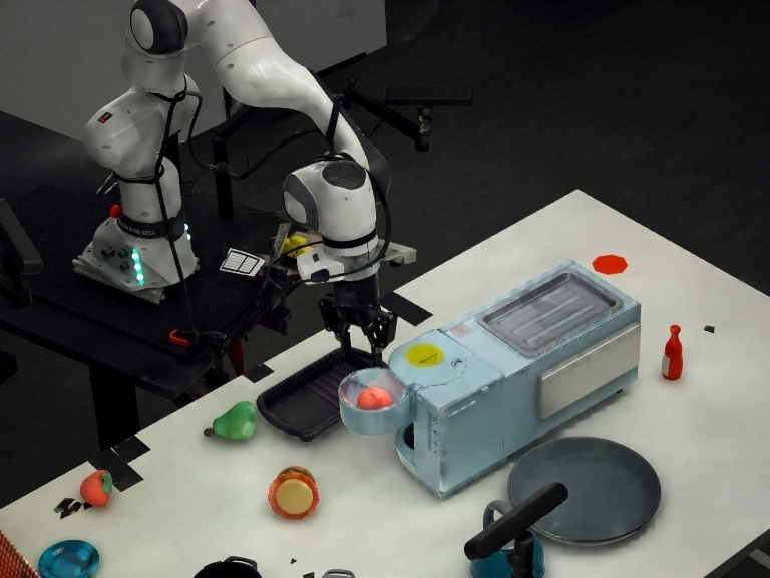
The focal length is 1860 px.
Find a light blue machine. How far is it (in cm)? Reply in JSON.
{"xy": [440, 377], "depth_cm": 307.6}
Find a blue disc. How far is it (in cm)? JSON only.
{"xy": [74, 564], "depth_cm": 304.2}
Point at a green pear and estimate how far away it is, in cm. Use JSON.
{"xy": [246, 423], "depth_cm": 323.6}
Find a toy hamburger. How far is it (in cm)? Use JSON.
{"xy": [293, 496], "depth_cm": 308.7}
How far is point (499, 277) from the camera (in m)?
3.64
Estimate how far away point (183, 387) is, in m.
3.41
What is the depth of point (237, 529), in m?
3.10
